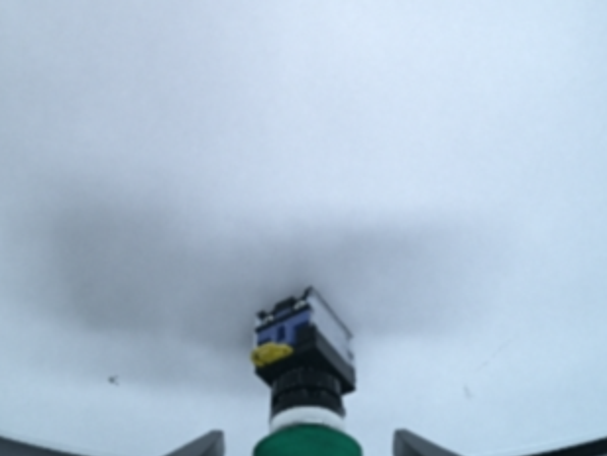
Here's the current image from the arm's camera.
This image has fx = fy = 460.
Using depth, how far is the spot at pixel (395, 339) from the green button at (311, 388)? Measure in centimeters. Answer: approximately 6.8 cm
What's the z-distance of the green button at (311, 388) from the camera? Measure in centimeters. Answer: approximately 16.2 cm
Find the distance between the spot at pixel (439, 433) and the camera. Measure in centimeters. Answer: approximately 26.2 cm
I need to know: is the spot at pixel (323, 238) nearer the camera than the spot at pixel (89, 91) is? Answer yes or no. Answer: no
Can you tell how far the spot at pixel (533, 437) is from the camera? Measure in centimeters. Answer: approximately 27.5 cm
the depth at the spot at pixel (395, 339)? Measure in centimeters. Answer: approximately 21.6 cm
